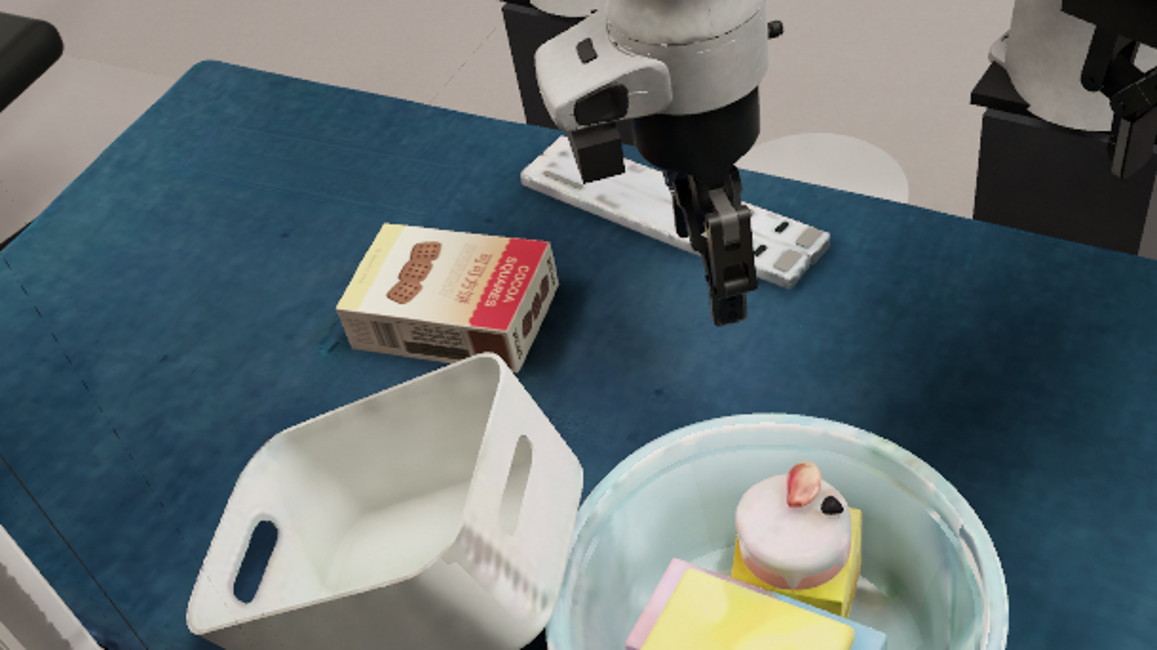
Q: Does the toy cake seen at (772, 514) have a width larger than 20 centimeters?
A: No
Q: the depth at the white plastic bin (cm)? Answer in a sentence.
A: It's roughly 94.6 centimeters from the lens.
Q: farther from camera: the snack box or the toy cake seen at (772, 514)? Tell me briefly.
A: The snack box, by depth.
